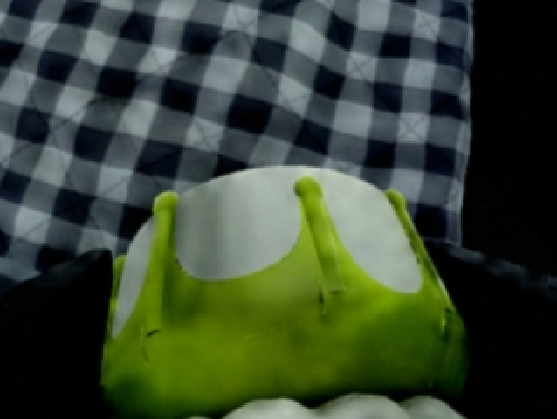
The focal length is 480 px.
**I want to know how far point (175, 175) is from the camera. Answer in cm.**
13.1 centimeters.

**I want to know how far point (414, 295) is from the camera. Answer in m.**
0.065 meters.

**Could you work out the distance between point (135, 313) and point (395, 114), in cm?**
10.4 centimeters.

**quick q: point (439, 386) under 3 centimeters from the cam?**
Nope.

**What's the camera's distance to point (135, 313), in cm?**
6.8 centimeters.

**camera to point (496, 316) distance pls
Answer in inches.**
3.3 inches.

